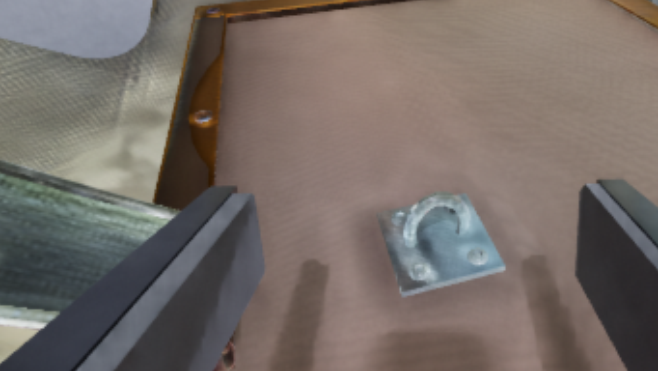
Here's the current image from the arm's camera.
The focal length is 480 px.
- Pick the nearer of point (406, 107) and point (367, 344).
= point (367, 344)
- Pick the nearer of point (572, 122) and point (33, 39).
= point (572, 122)
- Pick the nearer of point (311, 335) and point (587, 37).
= point (311, 335)
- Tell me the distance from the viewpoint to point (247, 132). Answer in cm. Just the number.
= 18.9
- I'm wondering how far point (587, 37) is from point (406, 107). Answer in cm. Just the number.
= 10.7
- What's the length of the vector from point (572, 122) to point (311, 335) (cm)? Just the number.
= 11.9
